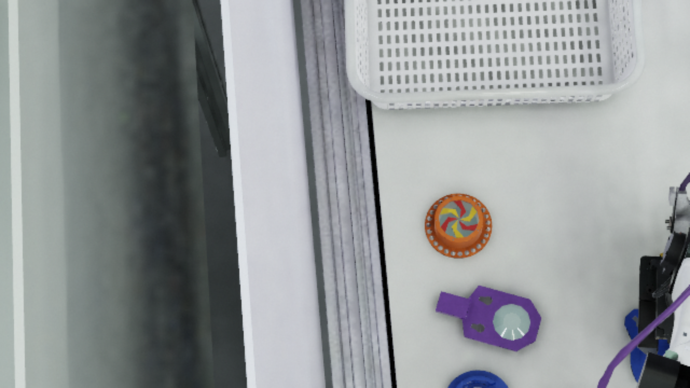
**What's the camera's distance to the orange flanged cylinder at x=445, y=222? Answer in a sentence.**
The distance from the camera to the orange flanged cylinder at x=445, y=222 is 1.89m.

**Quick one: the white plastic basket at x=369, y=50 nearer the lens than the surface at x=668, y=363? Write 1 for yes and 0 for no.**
0

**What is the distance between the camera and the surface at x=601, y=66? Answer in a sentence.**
Looking through the camera, the surface at x=601, y=66 is about 1.96m away.

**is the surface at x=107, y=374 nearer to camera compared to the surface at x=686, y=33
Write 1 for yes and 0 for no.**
1

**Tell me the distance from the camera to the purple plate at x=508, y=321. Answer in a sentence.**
The distance between the lens and the purple plate at x=508, y=321 is 1.86m.

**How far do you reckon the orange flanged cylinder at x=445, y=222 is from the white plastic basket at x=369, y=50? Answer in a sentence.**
The orange flanged cylinder at x=445, y=222 and the white plastic basket at x=369, y=50 sit about 0.25m from each other.

